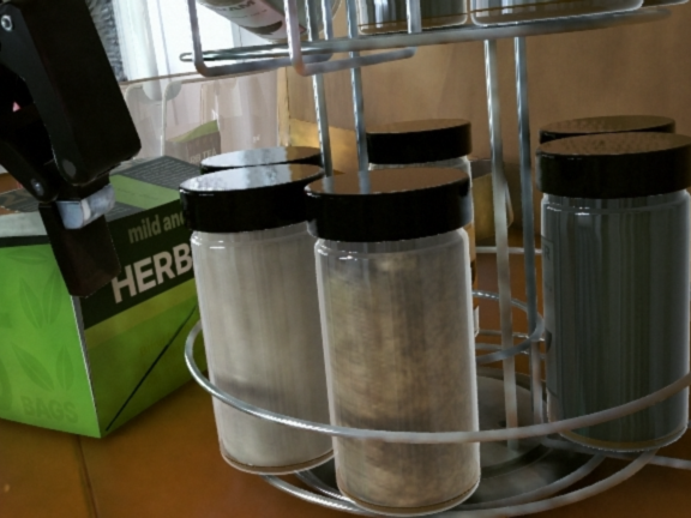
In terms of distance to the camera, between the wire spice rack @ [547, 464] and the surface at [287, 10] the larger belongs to the wire spice rack @ [547, 464].
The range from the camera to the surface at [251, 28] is twenty-nine centimetres.
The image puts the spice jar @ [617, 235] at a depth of twenty-four centimetres.
